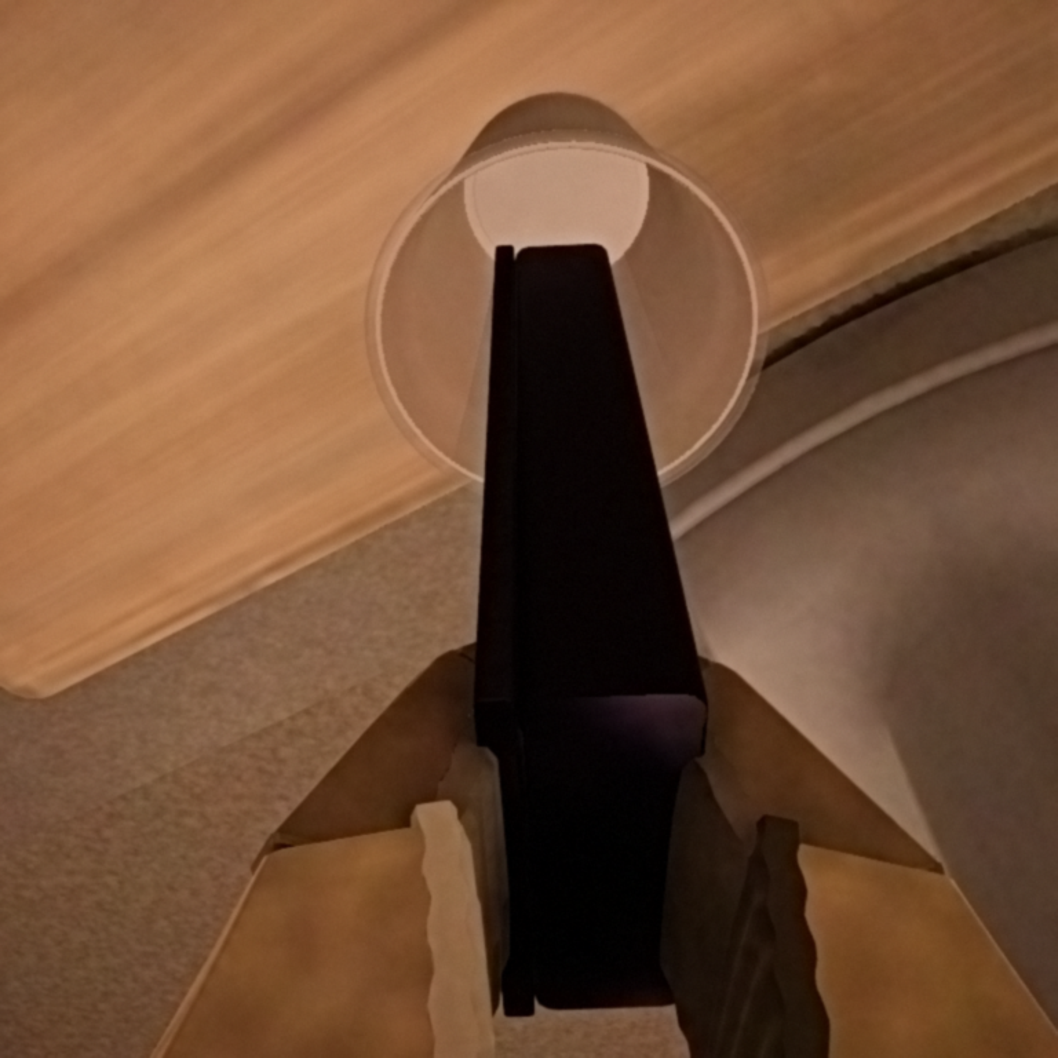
**Width across the black eraser, please. Report lengths in inches.**
0.9 inches, roughly.

